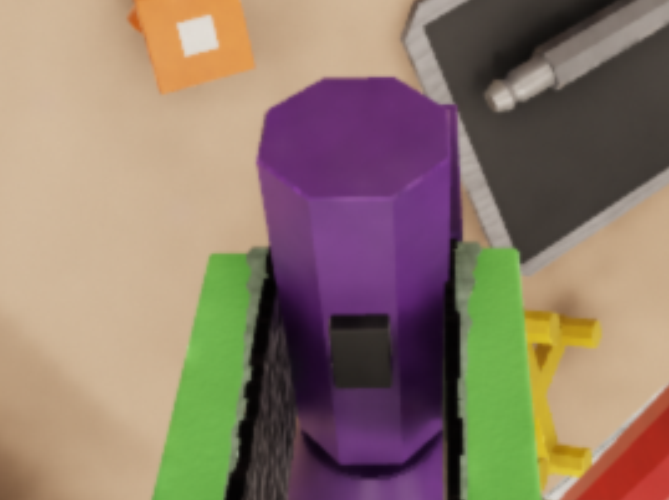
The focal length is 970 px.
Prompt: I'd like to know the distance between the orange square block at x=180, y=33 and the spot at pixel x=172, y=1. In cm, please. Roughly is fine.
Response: 1 cm

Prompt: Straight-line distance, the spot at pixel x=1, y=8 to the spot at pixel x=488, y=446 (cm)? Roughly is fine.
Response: 25 cm

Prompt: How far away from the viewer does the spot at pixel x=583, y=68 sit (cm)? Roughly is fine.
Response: 34 cm

